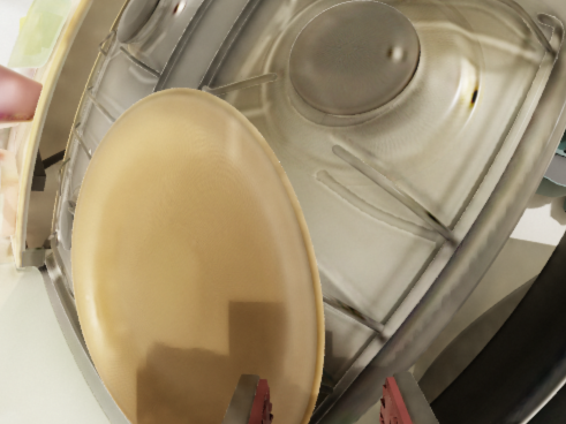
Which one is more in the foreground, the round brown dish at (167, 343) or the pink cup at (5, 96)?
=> The round brown dish is nearer.
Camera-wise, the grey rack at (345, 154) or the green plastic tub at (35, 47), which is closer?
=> The grey rack is nearer the lens.
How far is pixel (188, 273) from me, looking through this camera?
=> 171 mm.
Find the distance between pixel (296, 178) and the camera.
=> 168 mm, roughly.
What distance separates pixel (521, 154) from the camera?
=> Estimated at 105 mm.
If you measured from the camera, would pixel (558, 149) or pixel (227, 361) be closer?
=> Looks like pixel (227, 361).
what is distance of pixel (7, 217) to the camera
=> Maybe 353 mm.
